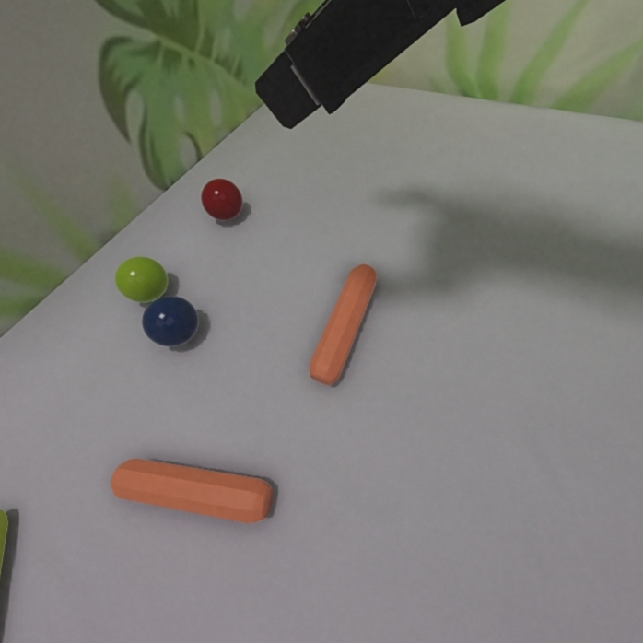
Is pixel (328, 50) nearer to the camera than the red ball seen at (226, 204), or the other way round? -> Pixel (328, 50)
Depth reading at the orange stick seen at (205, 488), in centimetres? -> 14.9 cm
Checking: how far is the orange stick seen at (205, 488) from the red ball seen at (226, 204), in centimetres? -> 20.1 cm
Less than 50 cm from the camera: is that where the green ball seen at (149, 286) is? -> Yes
